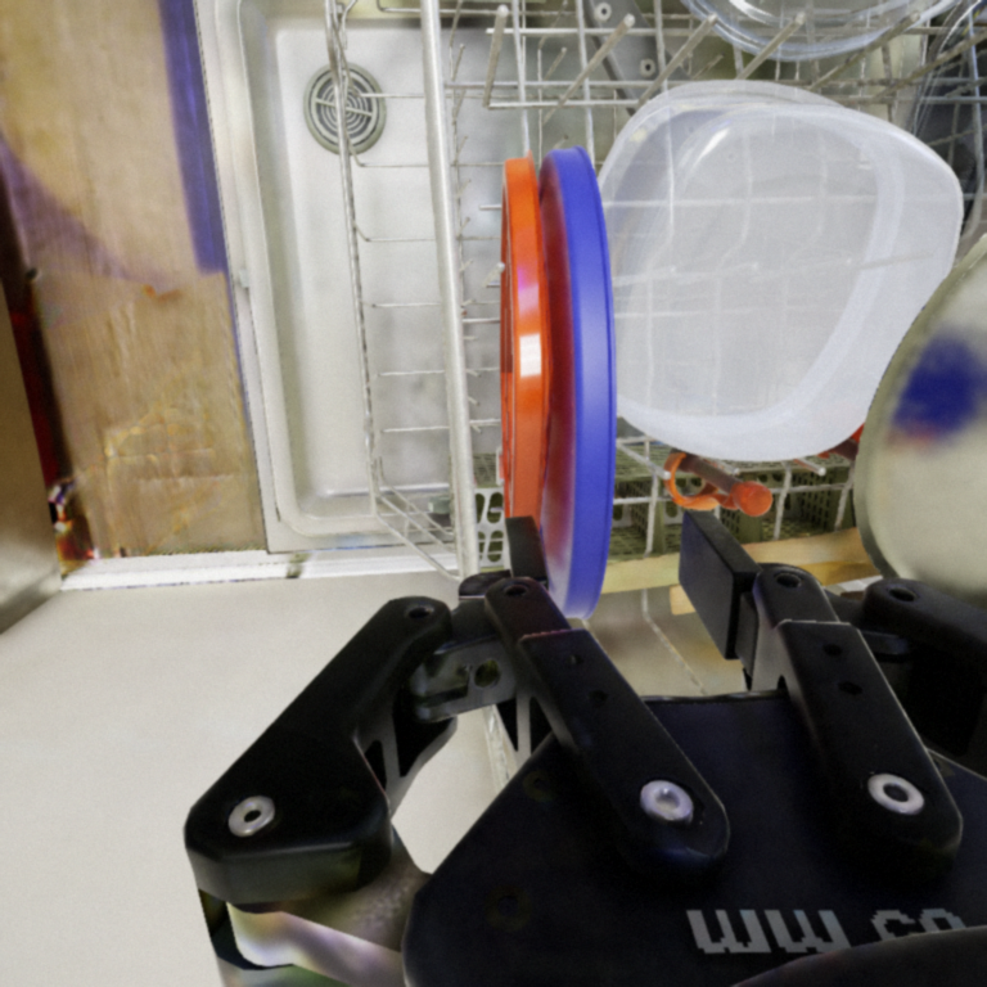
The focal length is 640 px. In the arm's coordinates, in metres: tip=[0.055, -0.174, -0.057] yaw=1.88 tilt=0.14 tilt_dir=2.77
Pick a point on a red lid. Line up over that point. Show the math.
Red lid: pixel (524, 213)
Where the gripper would land: (579, 515)
Offset right in the picture ≈ -0.006 m
Offset up in the picture ≈ 0.095 m
Picture right, in the arm's axes = (cos(yaw), sin(yaw)) = (cos(1.88), sin(1.88)) = (-0.304, 0.953)
Picture up, in the arm's axes = (-sin(yaw), cos(yaw)) = (-0.953, -0.304)
Move = offset right × picture right + offset up × picture up = -0.006 × (-0.304, 0.953) + 0.095 × (-0.953, -0.304) = (-0.089, -0.035) m
Target = tip + move = (0.055, -0.174) + (-0.089, -0.035) = (-0.034, -0.209) m
Distance to move = √((-0.089)² + (-0.035)²) = 0.096 m
Already lined up (within 0.02 m)? 0.096 ≥ 0.02, so no
